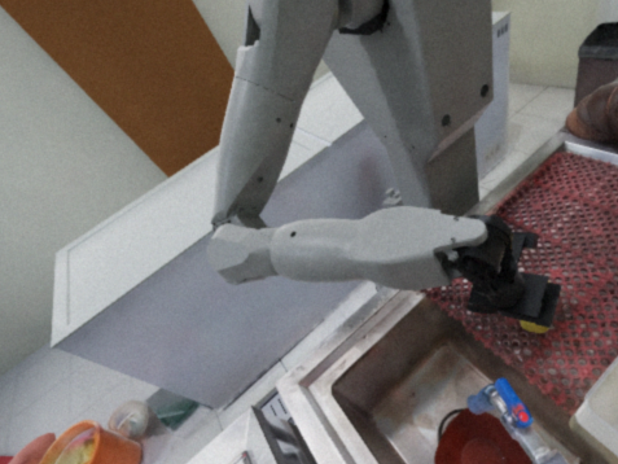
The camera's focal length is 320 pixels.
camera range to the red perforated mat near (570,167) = 69.6 centimeters
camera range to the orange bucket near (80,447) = 162.6 centimeters
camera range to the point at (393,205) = 116.8 centimeters
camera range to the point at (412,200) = 89.6 centimeters
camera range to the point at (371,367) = 68.4 centimeters
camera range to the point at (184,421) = 164.9 centimeters
